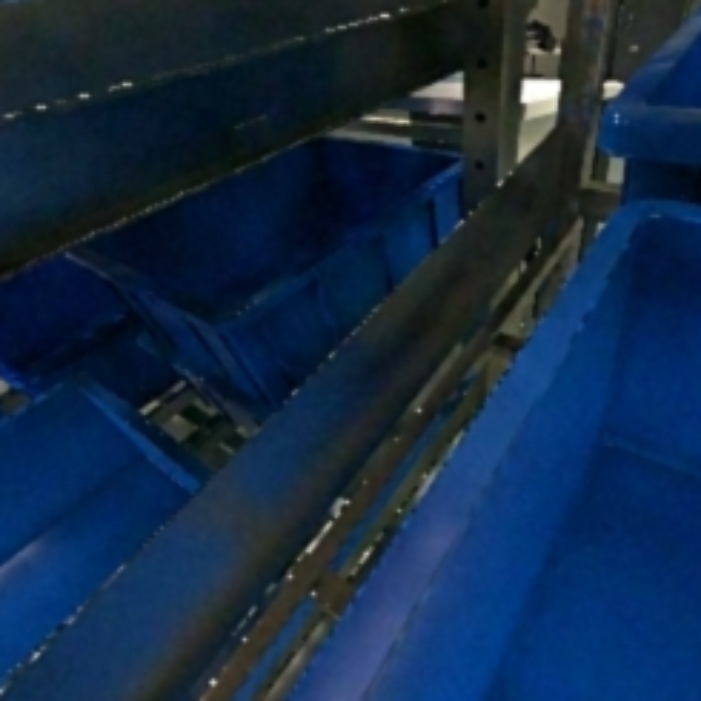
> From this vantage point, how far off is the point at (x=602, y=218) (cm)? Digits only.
44.0
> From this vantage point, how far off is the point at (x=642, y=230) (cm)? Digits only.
13.4
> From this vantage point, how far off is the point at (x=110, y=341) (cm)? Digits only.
83.8
